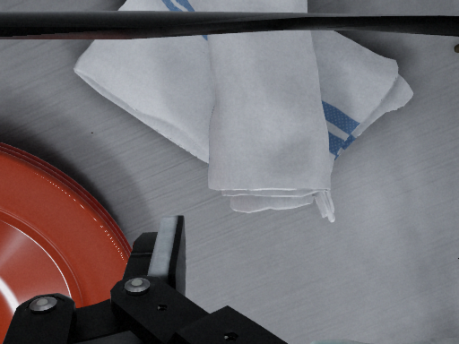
Operator: Does the red plate at <73, 187> sit on the left-hand side of the gripper in this picture? Write 1 for yes and 0 for no.
Robot: 1
Operator: Does the surface at <141, 227> sit on the left-hand side of the gripper in this picture? Write 1 for yes and 0 for no.
Robot: 1
Operator: Does the surface at <343, 45> sit on the left-hand side of the gripper in this picture? Write 1 for yes and 0 for no.
Robot: 0
